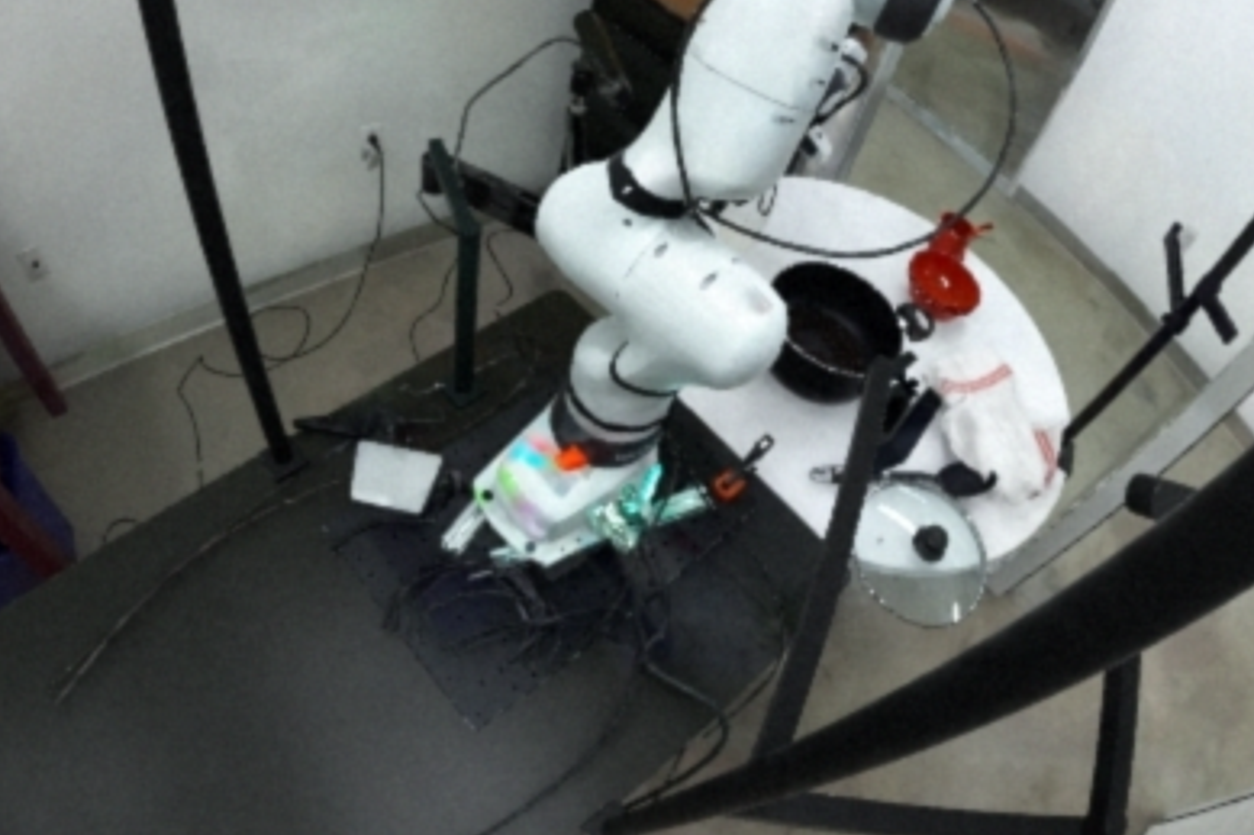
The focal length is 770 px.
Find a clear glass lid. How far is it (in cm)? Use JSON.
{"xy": [933, 549], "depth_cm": 98.3}
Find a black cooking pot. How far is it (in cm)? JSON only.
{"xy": [820, 282], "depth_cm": 126.8}
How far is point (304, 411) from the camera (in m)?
1.965
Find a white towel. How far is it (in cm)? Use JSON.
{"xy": [988, 443], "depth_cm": 110.5}
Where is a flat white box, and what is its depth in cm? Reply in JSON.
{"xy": [414, 472], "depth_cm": 91.2}
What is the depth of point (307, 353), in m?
2.072
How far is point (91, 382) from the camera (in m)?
1.958
